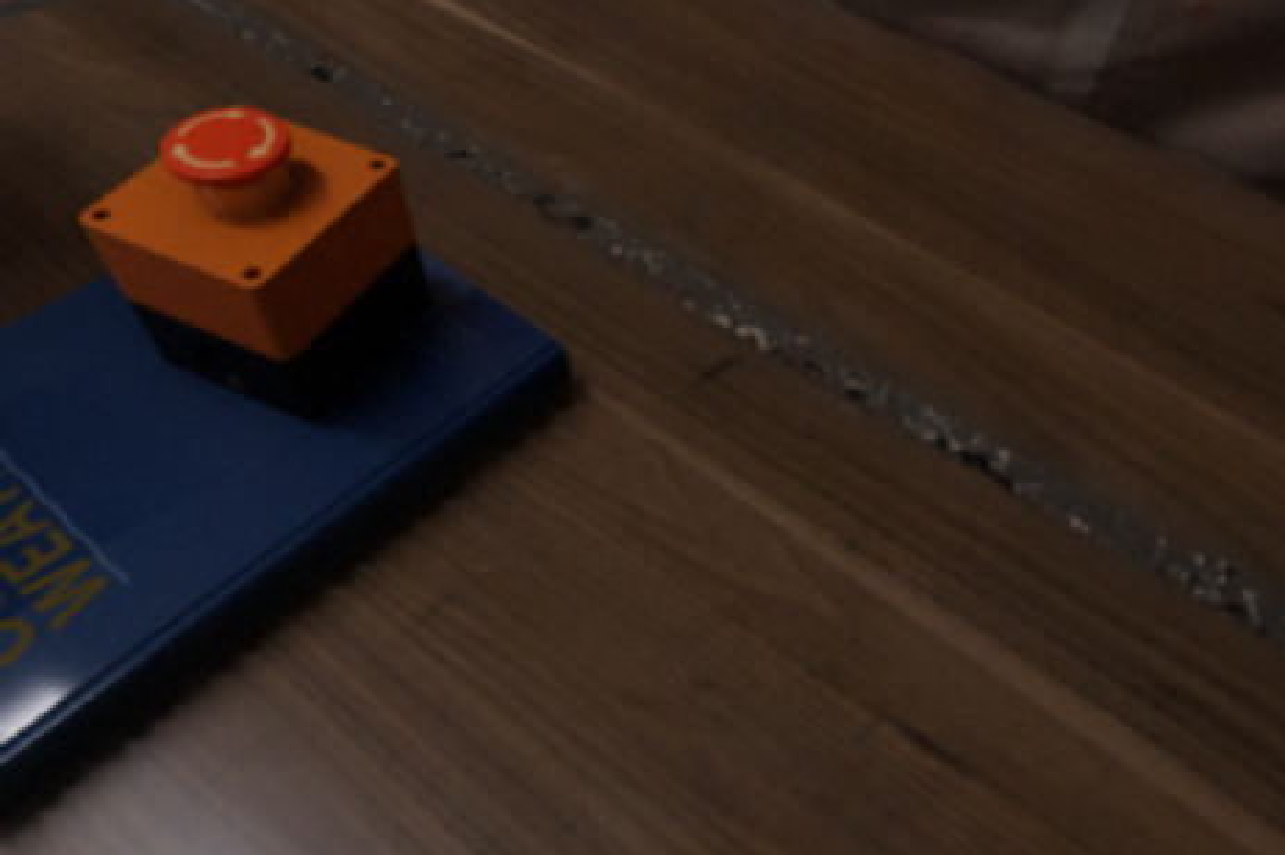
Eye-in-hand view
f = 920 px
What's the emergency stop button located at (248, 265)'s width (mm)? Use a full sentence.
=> The estimated width of the emergency stop button located at (248, 265) is 109 millimetres.
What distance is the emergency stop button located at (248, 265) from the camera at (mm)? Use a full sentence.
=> The camera is separated from the emergency stop button located at (248, 265) by 285 millimetres.
